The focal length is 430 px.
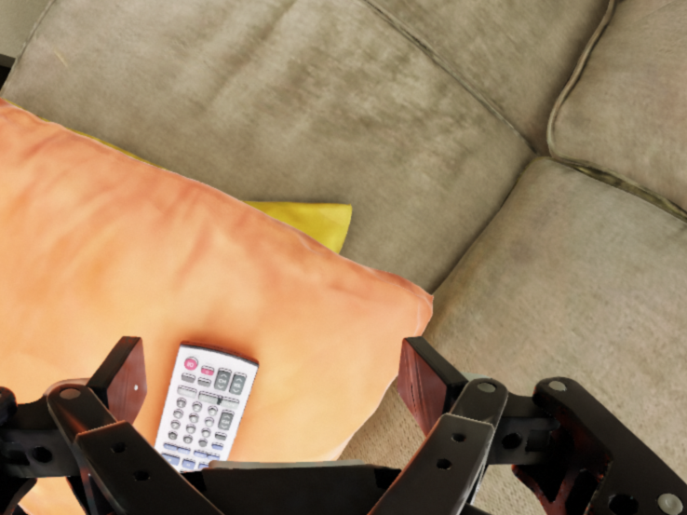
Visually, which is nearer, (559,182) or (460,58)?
(559,182)

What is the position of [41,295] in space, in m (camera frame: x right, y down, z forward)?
(-0.186, 0.029, 0.219)

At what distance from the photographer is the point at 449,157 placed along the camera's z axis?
458mm

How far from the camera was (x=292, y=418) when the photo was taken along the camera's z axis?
0.280 metres

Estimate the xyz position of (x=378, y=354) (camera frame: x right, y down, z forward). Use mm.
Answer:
(26, 69, 302)

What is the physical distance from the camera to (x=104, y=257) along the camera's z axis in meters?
0.231

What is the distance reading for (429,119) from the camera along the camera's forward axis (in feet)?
1.452

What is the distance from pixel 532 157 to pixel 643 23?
0.220 metres

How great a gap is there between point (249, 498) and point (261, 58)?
41.0 cm

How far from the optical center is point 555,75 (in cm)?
46.4

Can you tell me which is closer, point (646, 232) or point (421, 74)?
point (646, 232)

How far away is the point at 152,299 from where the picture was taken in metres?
0.246

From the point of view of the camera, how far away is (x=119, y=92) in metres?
0.372

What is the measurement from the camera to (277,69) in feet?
1.298

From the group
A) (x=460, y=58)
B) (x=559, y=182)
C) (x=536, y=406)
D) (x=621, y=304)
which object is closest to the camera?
(x=536, y=406)

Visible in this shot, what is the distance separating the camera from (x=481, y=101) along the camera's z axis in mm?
476

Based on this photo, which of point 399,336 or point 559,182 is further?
point 559,182

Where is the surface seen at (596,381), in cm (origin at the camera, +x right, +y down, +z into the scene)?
(20.3, 10.0, 29.2)

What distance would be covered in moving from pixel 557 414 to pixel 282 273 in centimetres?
21.3

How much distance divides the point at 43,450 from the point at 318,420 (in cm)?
22.4

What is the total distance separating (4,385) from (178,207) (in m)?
0.184

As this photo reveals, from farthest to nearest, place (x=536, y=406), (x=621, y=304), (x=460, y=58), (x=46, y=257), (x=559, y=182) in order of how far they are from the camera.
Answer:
(x=460, y=58)
(x=559, y=182)
(x=621, y=304)
(x=46, y=257)
(x=536, y=406)

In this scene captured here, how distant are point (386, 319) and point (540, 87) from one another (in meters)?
0.366
